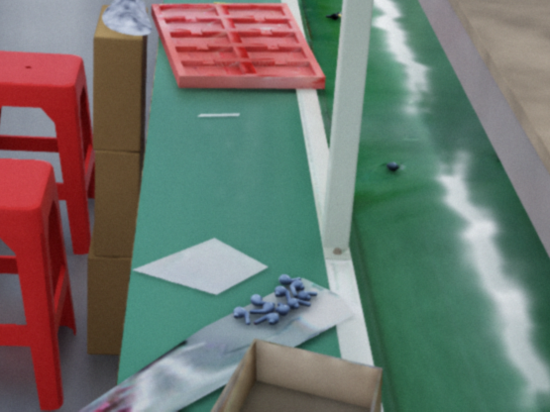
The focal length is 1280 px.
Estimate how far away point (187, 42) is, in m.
2.781
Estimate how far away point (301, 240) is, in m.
1.988
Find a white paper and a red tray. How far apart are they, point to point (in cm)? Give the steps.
White paper: pixel (223, 262), depth ~ 189.2 cm
Red tray: pixel (275, 53), depth ~ 275.2 cm
Offset across the image ~ 40.7 cm
Depth offset = 275.2 - 189.2 = 86.0 cm
Straight-line distance = sqrt(offset across the image**2 + depth offset**2) = sqrt(40.7**2 + 86.0**2) = 95.1 cm
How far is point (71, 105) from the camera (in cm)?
339.3
